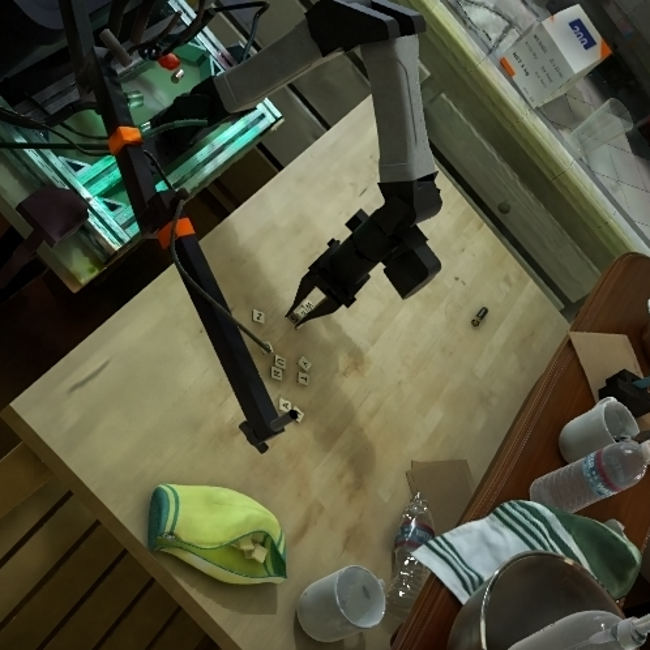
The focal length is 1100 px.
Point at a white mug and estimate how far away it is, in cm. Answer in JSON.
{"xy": [354, 598], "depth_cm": 143.7}
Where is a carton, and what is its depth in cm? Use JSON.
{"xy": [577, 43], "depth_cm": 240.4}
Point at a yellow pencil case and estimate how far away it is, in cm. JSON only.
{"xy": [248, 547], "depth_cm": 137.8}
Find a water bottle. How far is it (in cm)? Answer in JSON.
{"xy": [623, 469], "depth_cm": 145.8}
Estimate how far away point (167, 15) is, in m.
1.852
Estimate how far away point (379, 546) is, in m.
1.570
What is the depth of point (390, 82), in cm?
140.4
